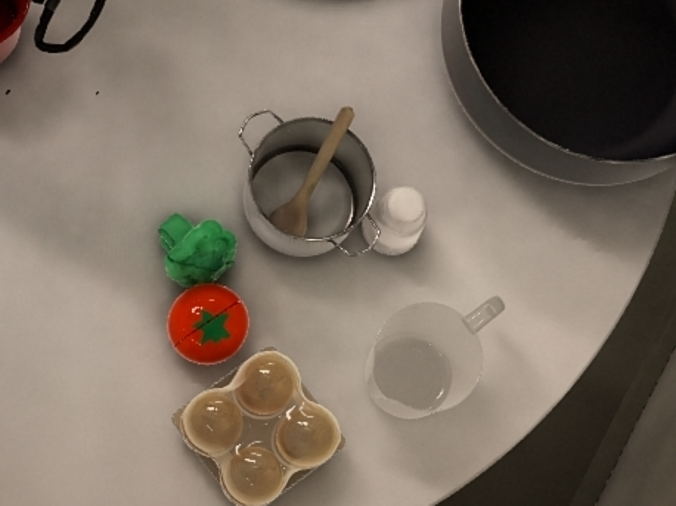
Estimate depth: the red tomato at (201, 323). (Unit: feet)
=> 5.7 ft
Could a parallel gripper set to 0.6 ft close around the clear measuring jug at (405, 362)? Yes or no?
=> Yes
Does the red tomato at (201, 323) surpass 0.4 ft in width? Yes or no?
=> No
